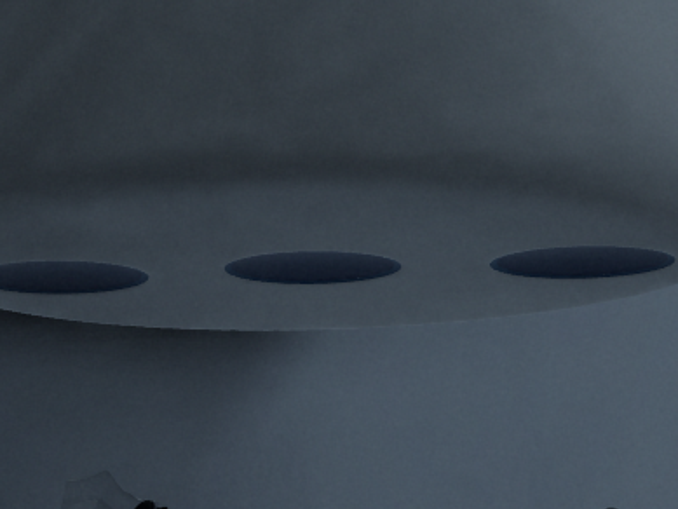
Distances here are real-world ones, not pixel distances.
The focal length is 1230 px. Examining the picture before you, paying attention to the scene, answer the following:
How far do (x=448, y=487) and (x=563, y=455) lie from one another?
0.032 meters

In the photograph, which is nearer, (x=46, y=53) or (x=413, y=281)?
(x=46, y=53)

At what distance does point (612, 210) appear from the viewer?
3.51 inches

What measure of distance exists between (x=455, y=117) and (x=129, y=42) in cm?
2.0

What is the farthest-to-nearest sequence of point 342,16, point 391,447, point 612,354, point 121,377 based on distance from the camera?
point 612,354 > point 391,447 > point 121,377 > point 342,16

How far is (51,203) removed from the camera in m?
0.085

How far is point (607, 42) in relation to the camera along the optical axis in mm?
77

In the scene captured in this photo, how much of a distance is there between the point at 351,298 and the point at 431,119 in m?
0.055

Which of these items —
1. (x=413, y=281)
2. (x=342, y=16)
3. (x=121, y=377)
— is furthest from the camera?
(x=121, y=377)

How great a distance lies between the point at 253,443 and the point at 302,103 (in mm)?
93

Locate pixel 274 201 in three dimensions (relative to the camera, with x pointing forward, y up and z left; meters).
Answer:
(0.086, 0.004, 0.004)

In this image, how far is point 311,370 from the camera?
17.0 centimetres

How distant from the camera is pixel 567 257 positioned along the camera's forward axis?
11.1 cm

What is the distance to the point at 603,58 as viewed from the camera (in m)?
0.077

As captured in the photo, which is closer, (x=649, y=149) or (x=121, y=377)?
(x=649, y=149)

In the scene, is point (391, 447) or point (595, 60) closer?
point (595, 60)

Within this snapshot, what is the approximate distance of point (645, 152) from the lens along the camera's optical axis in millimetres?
83

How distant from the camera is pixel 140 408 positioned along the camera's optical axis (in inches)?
5.85

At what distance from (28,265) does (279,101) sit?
4.4cm

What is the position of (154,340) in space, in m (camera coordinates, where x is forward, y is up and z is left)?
(0.152, -0.011, 0.023)

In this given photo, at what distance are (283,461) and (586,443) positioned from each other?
0.073 m

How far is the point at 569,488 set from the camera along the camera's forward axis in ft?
0.690

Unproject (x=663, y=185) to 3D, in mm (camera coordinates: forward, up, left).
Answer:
(86, 5, -23)
